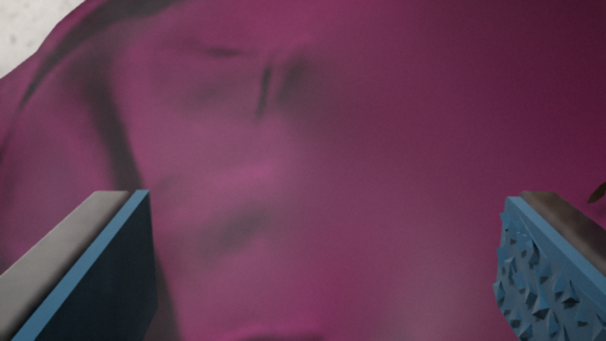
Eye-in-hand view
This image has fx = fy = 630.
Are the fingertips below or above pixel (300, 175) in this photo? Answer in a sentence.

The fingertips appear below pixel (300, 175) in the photo.

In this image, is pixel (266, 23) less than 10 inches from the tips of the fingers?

yes

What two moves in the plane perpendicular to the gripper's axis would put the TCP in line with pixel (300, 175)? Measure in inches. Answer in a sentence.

To line the gripper up with pixel (300, 175) in its own frame, it should move 0.2 inches left and 0.9 inches down.

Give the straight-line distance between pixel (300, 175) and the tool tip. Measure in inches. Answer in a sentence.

The distance separating pixel (300, 175) from the fingertips is 4.7 inches.

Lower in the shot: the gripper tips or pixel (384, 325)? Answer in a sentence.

Pixel (384, 325) is lower in the shot.

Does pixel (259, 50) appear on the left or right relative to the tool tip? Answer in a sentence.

Horizontally, pixel (259, 50) is offset from the gripper to the left.

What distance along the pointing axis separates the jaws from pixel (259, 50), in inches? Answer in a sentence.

Ignoring sideways offset, pixel (259, 50) is ahead of the fingertips along the tool axis by 5.8 inches.

